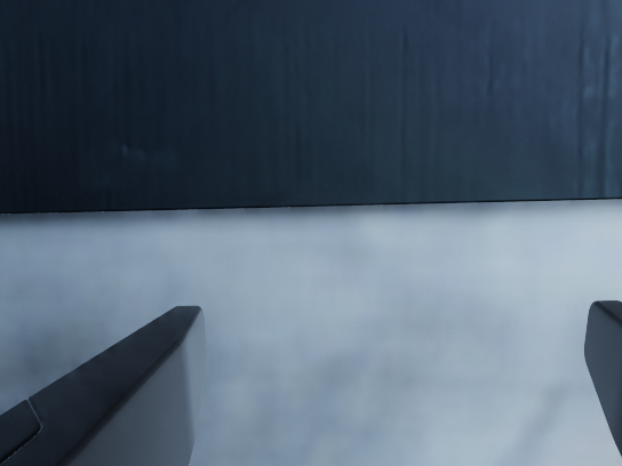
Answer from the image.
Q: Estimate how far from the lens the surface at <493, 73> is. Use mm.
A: approx. 121 millimeters
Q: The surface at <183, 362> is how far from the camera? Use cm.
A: approx. 9.5 centimeters
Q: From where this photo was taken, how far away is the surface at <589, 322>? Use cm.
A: approx. 10.8 centimeters
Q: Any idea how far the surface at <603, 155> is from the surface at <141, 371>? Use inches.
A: approx. 3.5 inches
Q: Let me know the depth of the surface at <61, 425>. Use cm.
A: approx. 7.1 centimeters
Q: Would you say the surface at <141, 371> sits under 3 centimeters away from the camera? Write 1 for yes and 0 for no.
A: 0
